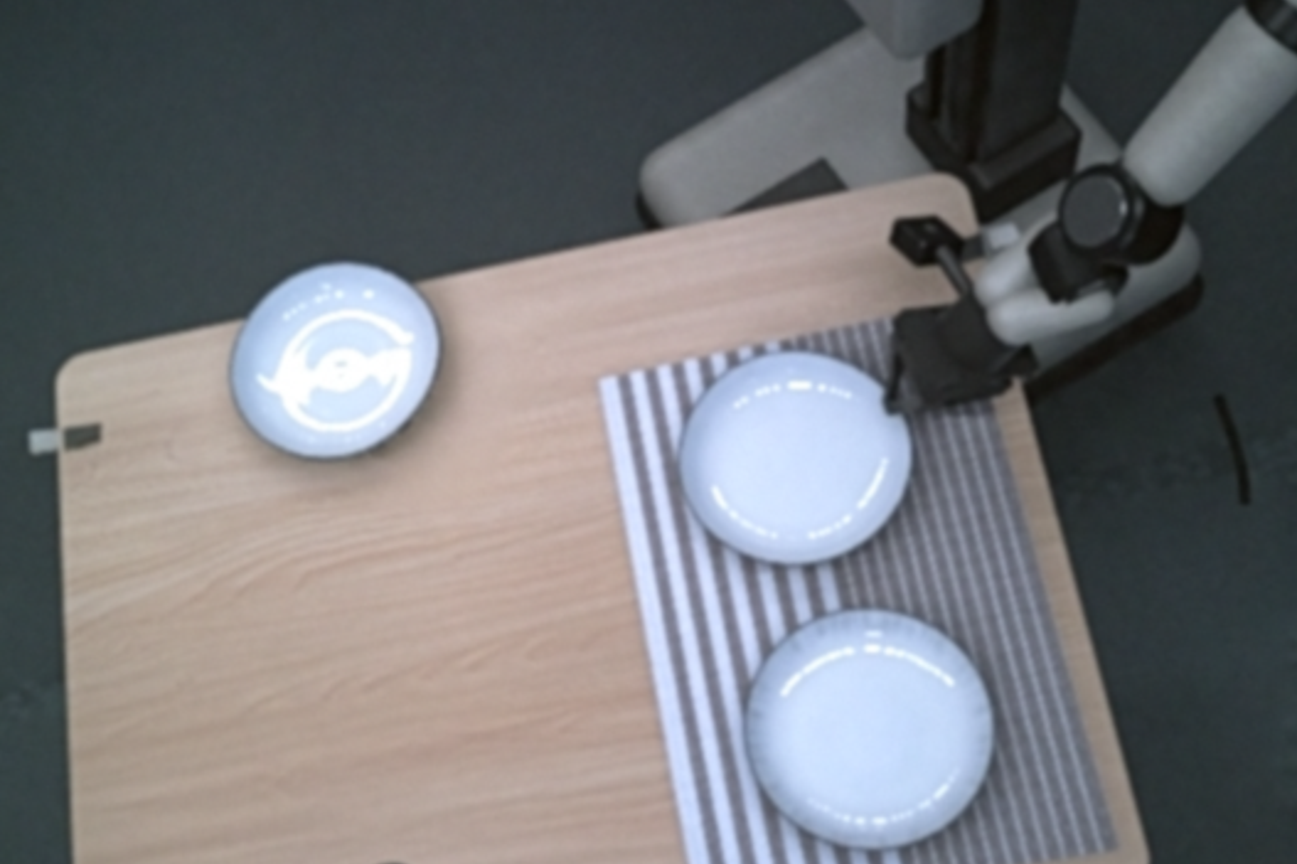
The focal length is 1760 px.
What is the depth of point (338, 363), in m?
1.494
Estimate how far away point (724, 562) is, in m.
1.380
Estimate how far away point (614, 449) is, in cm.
143.2
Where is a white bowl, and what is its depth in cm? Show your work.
Position in the image: (828, 702)
Edge pixels: (743, 729), (994, 729)
Size in pixels = 994 - 743 = 251 px
Actual size ≈ 18.0 cm
Depth = focal length × actual size / size in pixels = 1760 × 18.0 / 251 = 126.2 cm
